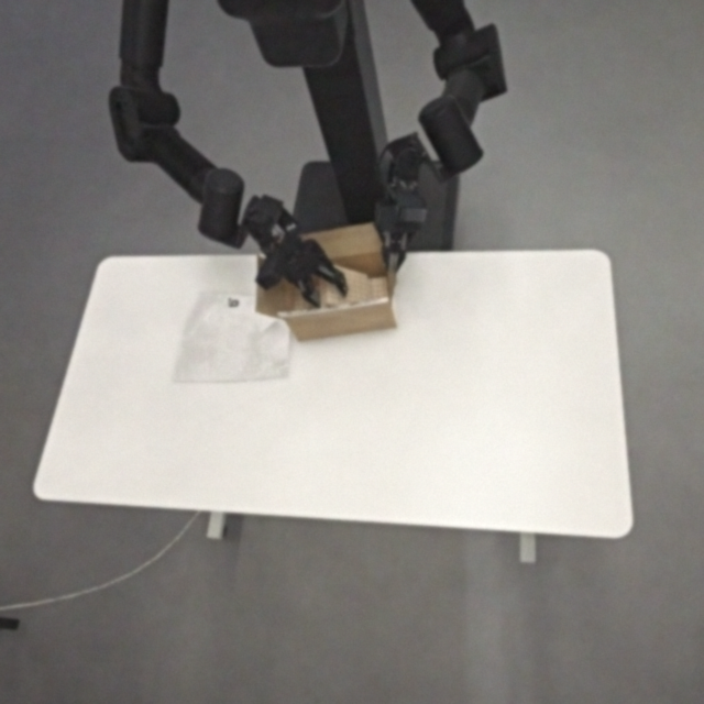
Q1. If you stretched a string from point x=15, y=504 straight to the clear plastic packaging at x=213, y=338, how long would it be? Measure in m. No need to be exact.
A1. approx 1.3 m

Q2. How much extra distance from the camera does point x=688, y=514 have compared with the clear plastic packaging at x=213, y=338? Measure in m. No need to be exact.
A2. Just about 0.4 m.

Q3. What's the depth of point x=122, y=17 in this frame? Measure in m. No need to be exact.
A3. That's 1.3 m.

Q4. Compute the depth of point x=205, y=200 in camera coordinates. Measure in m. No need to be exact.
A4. Roughly 1.2 m from the viewpoint.

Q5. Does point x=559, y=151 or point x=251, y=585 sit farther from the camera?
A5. point x=559, y=151

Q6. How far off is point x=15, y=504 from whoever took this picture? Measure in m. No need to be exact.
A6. Depth: 2.3 m.

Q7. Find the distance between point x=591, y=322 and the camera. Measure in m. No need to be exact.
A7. Roughly 1.3 m from the viewpoint.

